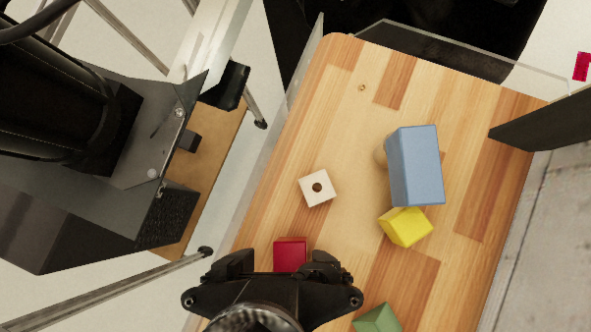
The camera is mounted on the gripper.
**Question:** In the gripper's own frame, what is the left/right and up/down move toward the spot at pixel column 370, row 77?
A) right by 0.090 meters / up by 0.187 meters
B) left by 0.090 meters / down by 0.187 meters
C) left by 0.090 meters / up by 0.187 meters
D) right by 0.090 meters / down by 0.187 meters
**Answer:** A) right by 0.090 meters / up by 0.187 meters

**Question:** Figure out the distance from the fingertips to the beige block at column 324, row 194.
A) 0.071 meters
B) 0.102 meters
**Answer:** A) 0.071 meters

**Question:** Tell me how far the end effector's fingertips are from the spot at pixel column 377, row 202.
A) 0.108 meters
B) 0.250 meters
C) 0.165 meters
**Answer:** A) 0.108 meters

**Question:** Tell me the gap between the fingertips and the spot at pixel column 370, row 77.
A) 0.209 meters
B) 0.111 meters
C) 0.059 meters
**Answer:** A) 0.209 meters

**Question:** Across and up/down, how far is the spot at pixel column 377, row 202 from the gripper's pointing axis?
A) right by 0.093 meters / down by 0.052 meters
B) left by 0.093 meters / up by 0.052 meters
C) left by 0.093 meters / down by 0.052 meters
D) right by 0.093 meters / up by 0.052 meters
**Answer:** D) right by 0.093 meters / up by 0.052 meters

